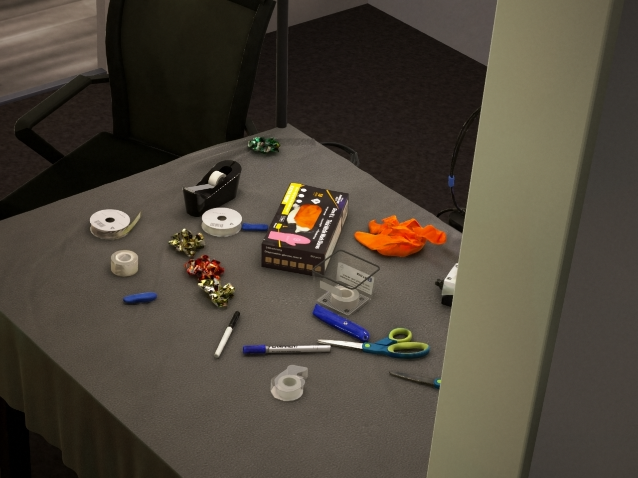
1. Hey, how wide's the clear box near 327,275? No need to be exact. Say it as you would aloud.
Thirteen centimetres.
2. Tell me the distance from the camera to the orange glove near 412,233. No need to be exact. Say it as you would aloud.
Two hundred ninety-eight centimetres.
3. How far into the scene is the clear box near 327,275, counting from the camera? No need to be exact. Say it as you would aloud.
Two hundred eighty-six centimetres.
4. how far between the white ribbon spool near 105,228 and the blue capped marker near 268,348
No need to be exact. Say it as you would aloud.
Fifty centimetres.
